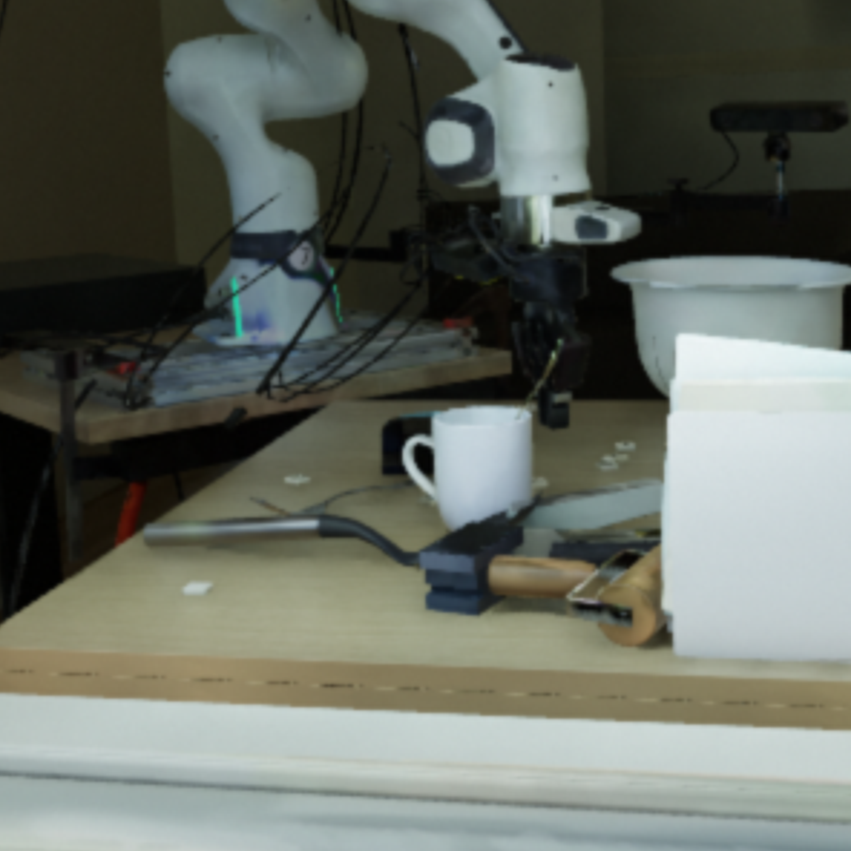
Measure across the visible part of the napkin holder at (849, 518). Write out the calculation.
Actual span ≈ 15.9 cm
Edges: (797, 414), (797, 660)
Apparent span = 660 − 414 = 246 px
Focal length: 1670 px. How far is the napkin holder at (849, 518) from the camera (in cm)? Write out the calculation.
Distance = focal length × actual span ÷ apparent span = 1670 × 15.9 ÷ 246 = 107.9 cm
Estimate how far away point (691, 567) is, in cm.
106.9
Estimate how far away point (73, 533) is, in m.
1.997
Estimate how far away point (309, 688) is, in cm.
111.2
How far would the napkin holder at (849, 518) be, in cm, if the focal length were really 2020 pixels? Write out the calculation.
Distance = focal length × actual span ÷ apparent span = 2020 × 15.9 ÷ 246 = 130.6 cm
